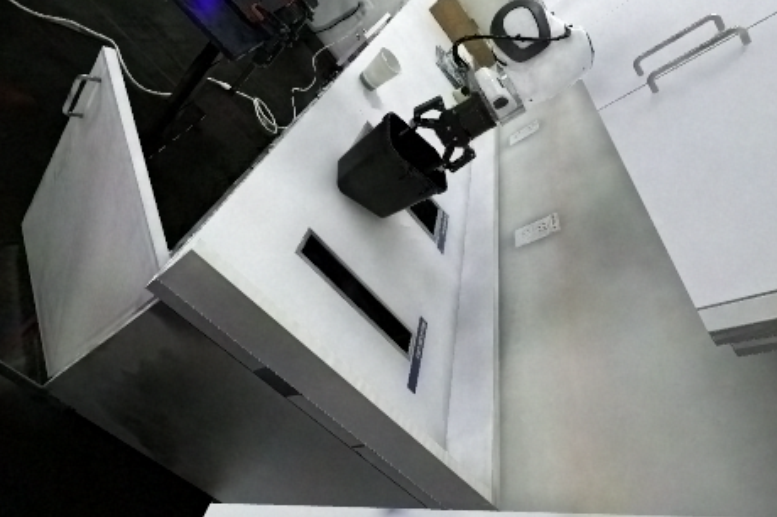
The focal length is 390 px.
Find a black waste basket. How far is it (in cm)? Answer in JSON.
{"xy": [382, 157], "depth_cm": 75.2}
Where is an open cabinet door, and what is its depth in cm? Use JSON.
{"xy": [81, 188], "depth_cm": 73.4}
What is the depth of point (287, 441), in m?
0.698
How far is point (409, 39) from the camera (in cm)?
165.7
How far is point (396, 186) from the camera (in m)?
0.808
